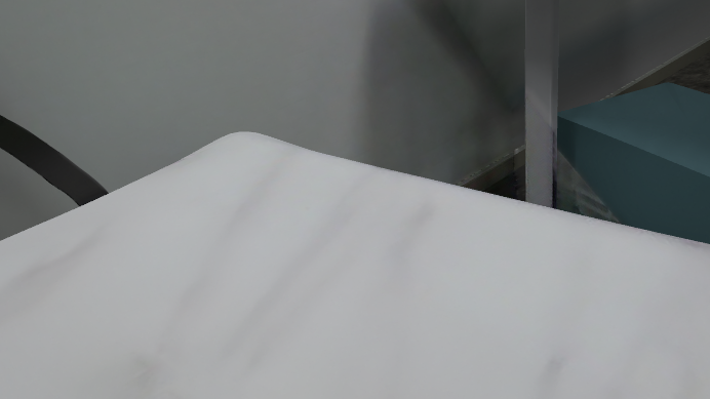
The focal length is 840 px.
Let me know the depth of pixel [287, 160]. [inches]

27 in.

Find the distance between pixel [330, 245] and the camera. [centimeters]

54 cm.

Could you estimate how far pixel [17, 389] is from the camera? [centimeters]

43 cm.

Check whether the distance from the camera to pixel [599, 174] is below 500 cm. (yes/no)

Yes.

